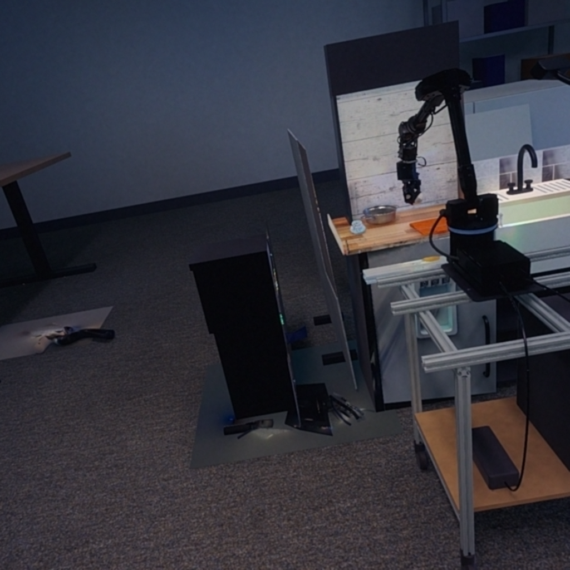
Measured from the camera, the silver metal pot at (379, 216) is 1353 mm away.
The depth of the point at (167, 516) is 1231 mm.
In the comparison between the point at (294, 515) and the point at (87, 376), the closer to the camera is the point at (294, 515).
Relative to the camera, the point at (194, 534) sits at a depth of 1170 mm.
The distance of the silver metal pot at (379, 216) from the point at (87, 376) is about 1310 mm.
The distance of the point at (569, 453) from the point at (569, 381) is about 153 mm.
